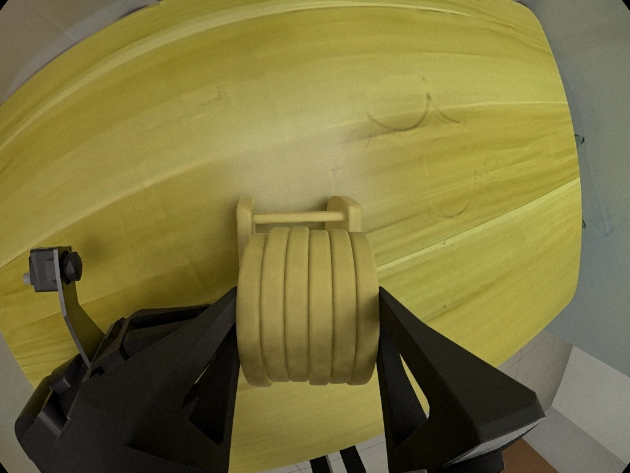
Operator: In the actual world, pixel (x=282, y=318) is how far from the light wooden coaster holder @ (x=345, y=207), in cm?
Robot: About 9.6 cm
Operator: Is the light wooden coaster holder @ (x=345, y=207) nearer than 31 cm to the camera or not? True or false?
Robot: True
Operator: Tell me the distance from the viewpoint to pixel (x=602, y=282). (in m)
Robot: About 0.314 m
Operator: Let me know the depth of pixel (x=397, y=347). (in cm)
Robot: About 7.5 cm
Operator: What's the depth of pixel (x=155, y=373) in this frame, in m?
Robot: About 0.047 m
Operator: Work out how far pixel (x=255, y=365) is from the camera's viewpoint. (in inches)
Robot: About 3.7 in
